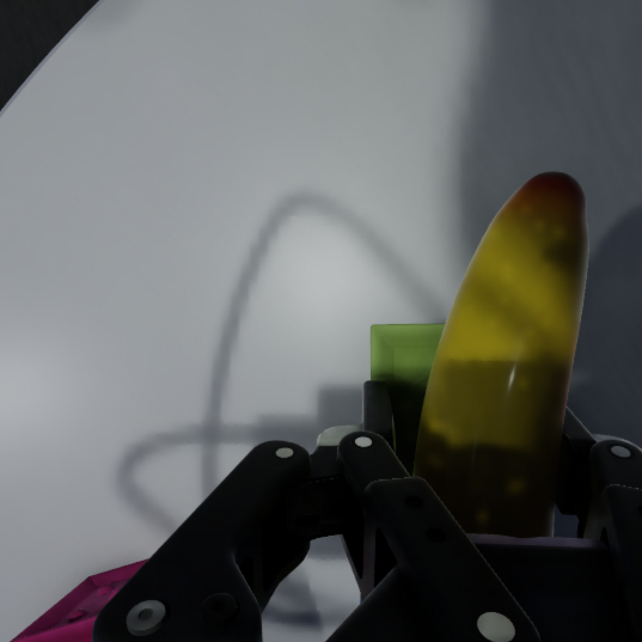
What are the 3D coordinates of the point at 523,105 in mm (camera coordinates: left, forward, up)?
(-89, 227, 95)

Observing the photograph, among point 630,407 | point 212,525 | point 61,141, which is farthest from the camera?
point 61,141

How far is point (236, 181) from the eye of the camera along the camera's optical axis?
0.24m

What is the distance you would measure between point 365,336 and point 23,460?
16.6cm

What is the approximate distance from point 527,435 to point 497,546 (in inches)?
1.46

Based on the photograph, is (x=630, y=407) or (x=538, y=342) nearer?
(x=538, y=342)

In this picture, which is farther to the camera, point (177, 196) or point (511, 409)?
point (177, 196)

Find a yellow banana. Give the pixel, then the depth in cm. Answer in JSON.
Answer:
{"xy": [494, 434], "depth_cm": 12.3}

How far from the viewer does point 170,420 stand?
23.6cm

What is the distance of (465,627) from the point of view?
0.224 feet

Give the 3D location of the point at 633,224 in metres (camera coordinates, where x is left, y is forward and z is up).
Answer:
(-0.135, 0.220, 0.042)

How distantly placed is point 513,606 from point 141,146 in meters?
0.24

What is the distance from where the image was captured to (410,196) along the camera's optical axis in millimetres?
230

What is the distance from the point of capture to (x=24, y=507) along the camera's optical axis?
0.24 meters

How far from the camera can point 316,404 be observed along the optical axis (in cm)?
23.0

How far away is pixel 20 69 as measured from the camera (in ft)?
3.46

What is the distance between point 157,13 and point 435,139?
0.14 m

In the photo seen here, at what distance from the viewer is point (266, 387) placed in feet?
0.76
